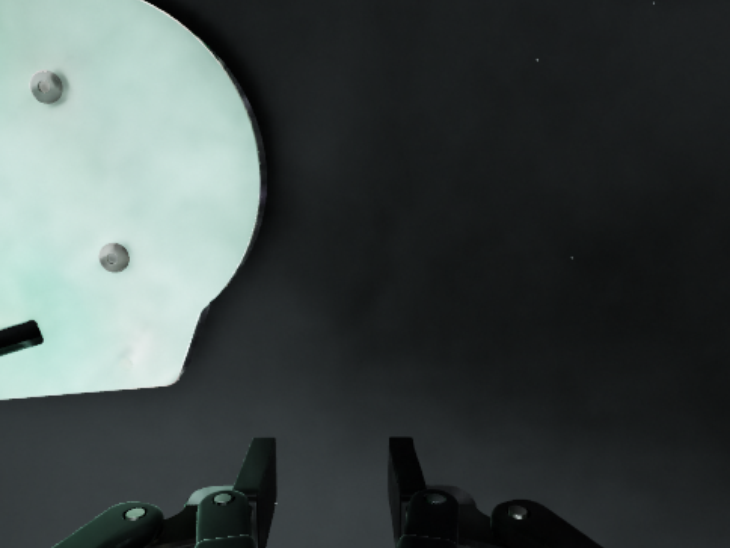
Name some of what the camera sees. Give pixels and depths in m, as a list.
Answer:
- metal plate (0,181): 0.226 m

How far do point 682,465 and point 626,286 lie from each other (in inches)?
3.83

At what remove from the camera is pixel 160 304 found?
238mm

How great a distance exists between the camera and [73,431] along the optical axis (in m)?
0.270

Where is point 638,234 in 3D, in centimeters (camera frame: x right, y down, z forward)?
(12.2, -1.7, 26.1)

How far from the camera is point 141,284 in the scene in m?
0.236

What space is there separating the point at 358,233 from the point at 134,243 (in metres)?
0.095

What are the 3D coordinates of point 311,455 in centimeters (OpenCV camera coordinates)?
(-2.6, 8.8, 27.7)

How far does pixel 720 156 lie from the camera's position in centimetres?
25.6

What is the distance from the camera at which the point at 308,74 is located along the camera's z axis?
243 mm

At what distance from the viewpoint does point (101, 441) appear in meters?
0.272

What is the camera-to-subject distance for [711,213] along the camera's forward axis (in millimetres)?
261

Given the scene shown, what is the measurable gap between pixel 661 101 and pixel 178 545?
248mm

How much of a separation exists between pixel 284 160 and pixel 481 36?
0.320 feet

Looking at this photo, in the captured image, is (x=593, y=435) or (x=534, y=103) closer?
(x=534, y=103)

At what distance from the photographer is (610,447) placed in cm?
28.1

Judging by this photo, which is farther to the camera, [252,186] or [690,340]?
[690,340]
